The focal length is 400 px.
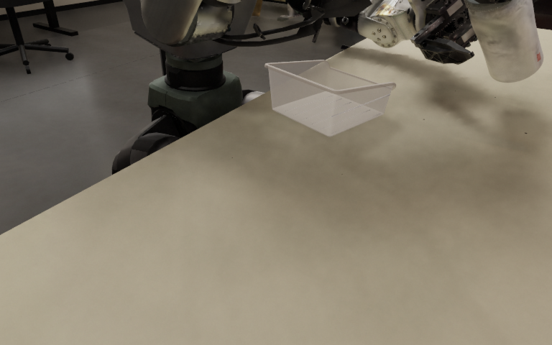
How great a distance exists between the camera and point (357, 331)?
204 millimetres

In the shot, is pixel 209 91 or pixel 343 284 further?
pixel 209 91

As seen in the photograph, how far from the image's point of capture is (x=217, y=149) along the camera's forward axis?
1.181ft

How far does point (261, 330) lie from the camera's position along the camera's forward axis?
0.203 m

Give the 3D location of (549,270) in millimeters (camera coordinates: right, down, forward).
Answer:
(166, 60, 244)

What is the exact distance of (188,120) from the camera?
0.597 metres

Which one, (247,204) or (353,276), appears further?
(247,204)

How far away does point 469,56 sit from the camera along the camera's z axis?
40.6cm

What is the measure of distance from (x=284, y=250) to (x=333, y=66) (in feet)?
1.278

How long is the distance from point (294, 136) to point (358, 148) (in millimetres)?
62

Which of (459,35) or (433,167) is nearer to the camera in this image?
(433,167)

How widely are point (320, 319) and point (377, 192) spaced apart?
0.129 m

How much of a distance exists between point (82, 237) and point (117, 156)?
35.5 centimetres

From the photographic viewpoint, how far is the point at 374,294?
0.225 m

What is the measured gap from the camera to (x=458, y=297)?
22.4 cm

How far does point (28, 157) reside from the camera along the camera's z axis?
72.64 inches

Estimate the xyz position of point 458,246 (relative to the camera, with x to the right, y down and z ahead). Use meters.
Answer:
(0.119, 0.048, 0.261)
